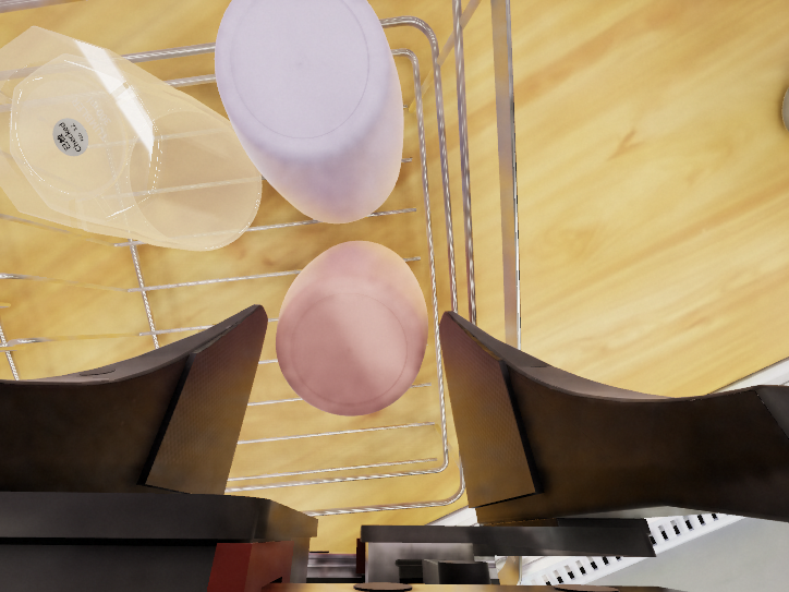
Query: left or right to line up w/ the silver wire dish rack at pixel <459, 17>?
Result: Right for the silver wire dish rack at pixel <459, 17>.
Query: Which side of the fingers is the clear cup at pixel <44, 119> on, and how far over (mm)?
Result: Just about 110 mm left.
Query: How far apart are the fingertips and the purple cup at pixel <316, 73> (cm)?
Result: Estimated at 8.1 cm.
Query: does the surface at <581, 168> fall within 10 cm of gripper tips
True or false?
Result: false
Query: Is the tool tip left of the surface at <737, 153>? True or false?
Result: true
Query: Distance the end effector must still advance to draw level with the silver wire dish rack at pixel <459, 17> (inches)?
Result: Roughly 4.0 in.
